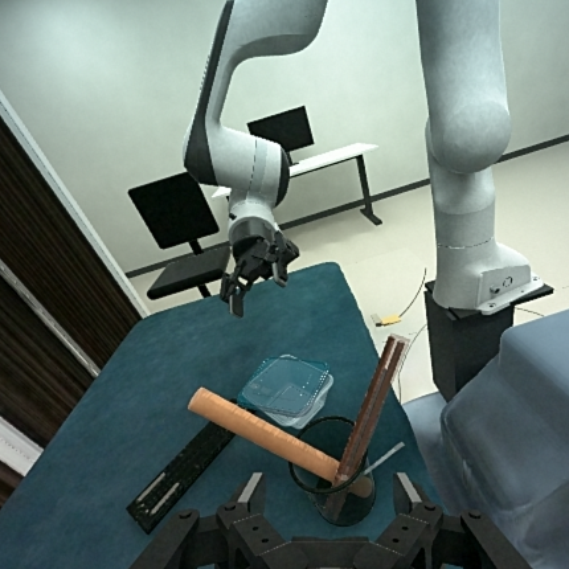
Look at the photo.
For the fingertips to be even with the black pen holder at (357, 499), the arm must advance 17.5 centimetres.
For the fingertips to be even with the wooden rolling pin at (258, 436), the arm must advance 14.0 centimetres.
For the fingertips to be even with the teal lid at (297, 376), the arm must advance 33.5 centimetres.
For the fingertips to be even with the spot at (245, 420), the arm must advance 13.4 centimetres.
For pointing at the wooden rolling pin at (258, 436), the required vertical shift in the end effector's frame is down.
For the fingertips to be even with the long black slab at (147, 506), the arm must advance 28.0 centimetres.
